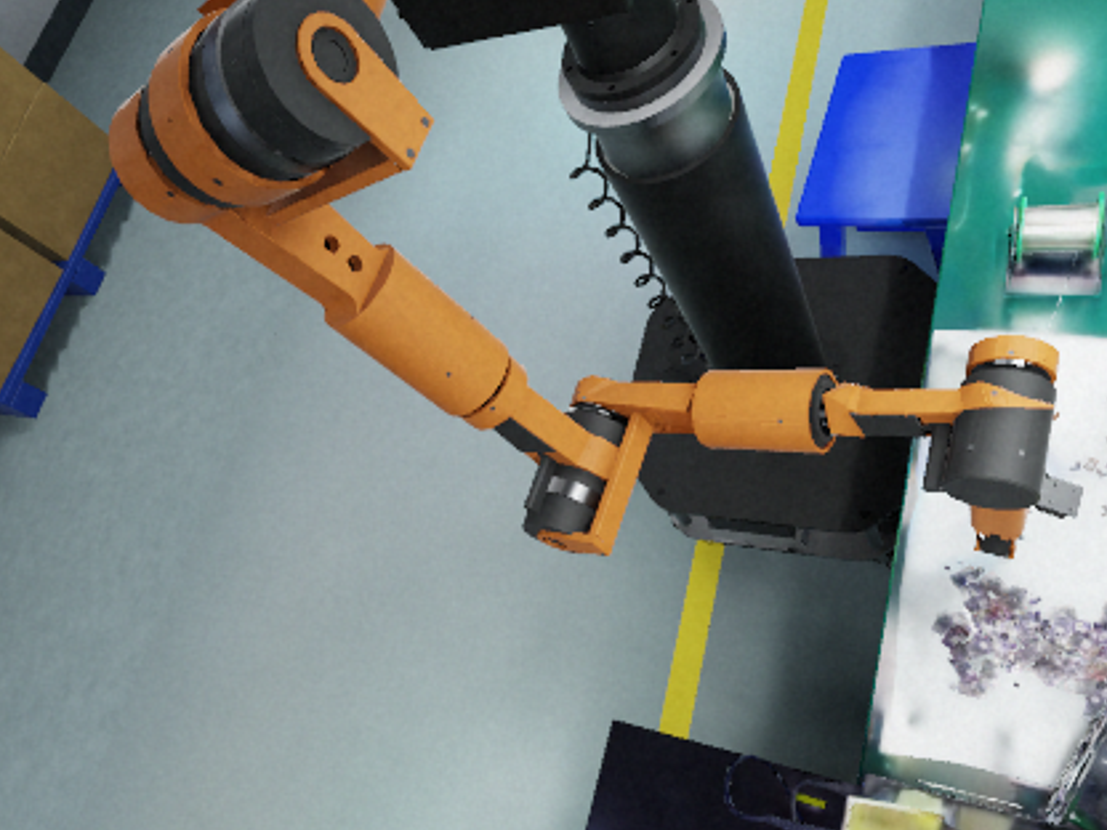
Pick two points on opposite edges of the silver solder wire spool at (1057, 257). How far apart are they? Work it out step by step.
Actual size ≈ 9.7 cm
Edge pixels: (1057, 204), (1057, 294)
Size in pixels = 294 - 204 = 90 px
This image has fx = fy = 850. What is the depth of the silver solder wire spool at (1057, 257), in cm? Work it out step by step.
Distance = focal length * actual size / size in pixels = 850 * 9.7 / 90 = 91.6 cm
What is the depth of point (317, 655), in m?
2.061
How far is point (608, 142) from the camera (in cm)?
84.3
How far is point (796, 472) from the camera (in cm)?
128.8
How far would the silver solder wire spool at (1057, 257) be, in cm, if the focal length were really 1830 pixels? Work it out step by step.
Distance = focal length * actual size / size in pixels = 1830 * 9.7 / 90 = 197.2 cm
